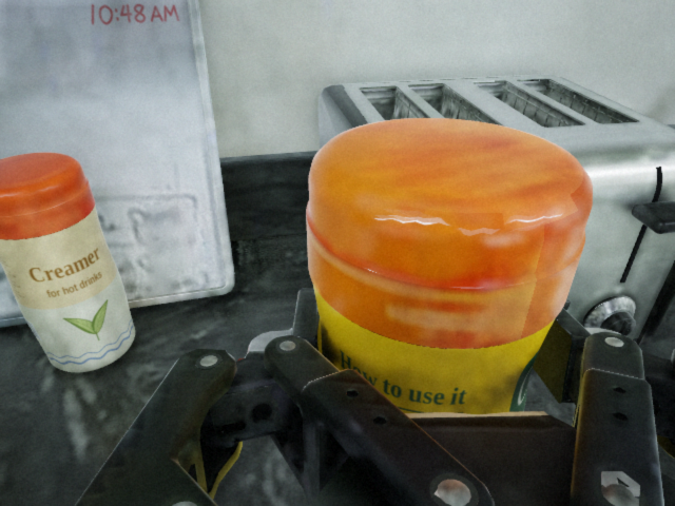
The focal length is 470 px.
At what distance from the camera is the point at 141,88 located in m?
0.408

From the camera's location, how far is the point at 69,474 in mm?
324

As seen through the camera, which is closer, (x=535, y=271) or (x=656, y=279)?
(x=535, y=271)

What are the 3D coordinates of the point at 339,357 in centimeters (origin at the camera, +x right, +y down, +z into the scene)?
(0.0, 3.0, 13.4)

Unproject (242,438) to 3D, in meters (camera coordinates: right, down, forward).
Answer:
(-0.023, 0.045, 0.114)

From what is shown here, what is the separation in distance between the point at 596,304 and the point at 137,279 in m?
0.405

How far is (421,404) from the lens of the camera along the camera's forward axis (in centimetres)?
12.4

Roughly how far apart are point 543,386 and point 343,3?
0.396 m

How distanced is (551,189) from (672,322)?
0.453 meters

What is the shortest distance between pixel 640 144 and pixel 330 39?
0.975 ft

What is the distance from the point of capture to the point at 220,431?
0.112 m

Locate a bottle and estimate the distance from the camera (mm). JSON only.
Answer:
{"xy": [74, 331], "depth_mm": 365}

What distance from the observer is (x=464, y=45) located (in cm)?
50.4

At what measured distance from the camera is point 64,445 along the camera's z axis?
0.342m

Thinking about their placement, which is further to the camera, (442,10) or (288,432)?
(442,10)

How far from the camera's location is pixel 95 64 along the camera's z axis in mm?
397

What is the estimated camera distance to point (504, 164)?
0.113 metres
